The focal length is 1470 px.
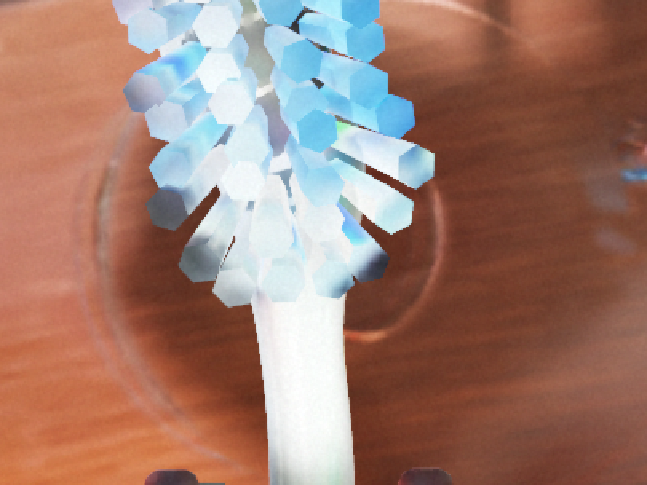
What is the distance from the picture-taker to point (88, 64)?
24.0 cm

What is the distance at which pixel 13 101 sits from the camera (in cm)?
24.2

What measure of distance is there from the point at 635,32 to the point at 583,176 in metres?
0.02

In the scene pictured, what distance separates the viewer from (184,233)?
0.763 feet

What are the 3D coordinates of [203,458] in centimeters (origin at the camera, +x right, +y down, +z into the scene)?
(-1.9, 3.3, 22.7)

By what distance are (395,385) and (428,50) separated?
0.171 feet

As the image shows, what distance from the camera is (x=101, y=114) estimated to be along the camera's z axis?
0.782ft

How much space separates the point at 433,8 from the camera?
0.752 feet

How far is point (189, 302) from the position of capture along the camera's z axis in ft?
0.76

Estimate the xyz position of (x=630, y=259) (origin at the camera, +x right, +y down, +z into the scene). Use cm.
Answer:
(4.5, 0.2, 21.8)

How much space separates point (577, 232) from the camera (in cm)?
22.0

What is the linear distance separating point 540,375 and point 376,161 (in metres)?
0.13

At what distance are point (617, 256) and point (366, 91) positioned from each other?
0.436 ft

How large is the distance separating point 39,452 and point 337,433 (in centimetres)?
13.2

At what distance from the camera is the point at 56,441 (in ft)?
0.76

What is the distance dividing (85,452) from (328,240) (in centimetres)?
14.6

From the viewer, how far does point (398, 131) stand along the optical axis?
93 mm

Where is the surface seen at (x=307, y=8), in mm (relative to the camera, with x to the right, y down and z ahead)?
(-1, -17, 104)
